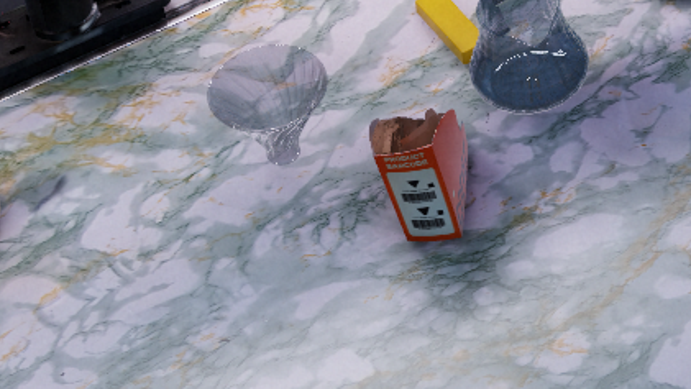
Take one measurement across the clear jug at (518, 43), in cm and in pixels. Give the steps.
Physical span: about 10.4 cm
Opposite edges: (477, 40), (587, 50)
Span in the image = sqrt((587 - 477)^2 + (50 - 40)^2) = 110 px
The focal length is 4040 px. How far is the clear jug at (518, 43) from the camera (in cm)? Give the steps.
Distance from the camera = focal length * physical span / span in the image = 4040 * 10.4 / 110 = 382.0 cm
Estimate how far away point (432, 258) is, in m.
3.564
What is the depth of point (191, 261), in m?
3.616
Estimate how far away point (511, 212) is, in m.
3.586
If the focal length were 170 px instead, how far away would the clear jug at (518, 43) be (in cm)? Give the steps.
Distance from the camera = focal length * physical span / span in the image = 170 * 10.4 / 110 = 16.1 cm
